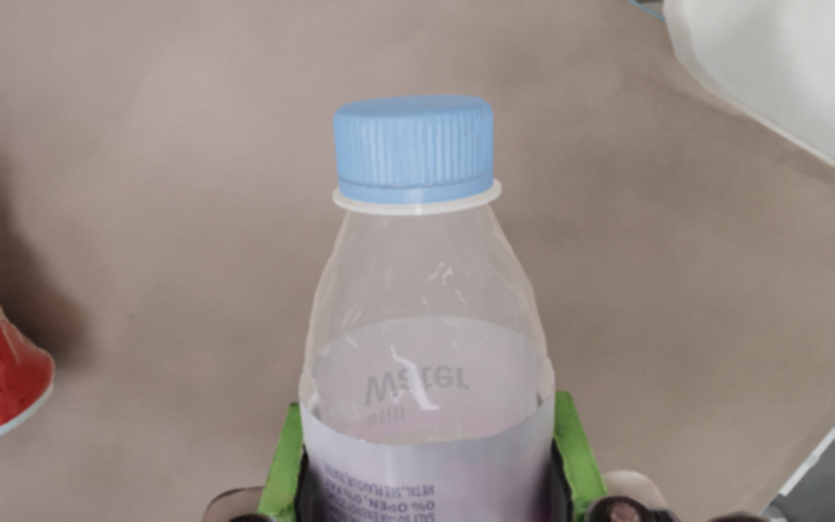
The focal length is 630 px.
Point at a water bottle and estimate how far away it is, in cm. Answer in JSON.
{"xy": [454, 366], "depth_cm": 11.3}
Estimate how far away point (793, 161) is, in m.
0.241
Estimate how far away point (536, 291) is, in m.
0.258
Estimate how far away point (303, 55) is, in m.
0.222
